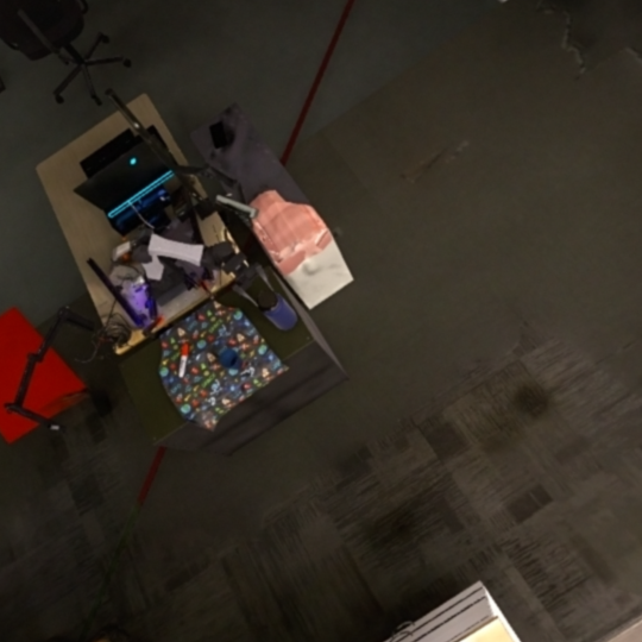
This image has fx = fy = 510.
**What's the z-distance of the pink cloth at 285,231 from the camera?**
I'd estimate 2.28 m.

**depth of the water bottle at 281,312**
1.84 m, roughly.

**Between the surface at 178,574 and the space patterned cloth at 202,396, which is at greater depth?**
the surface at 178,574

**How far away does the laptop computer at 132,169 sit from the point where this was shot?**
It's 2.17 m away.

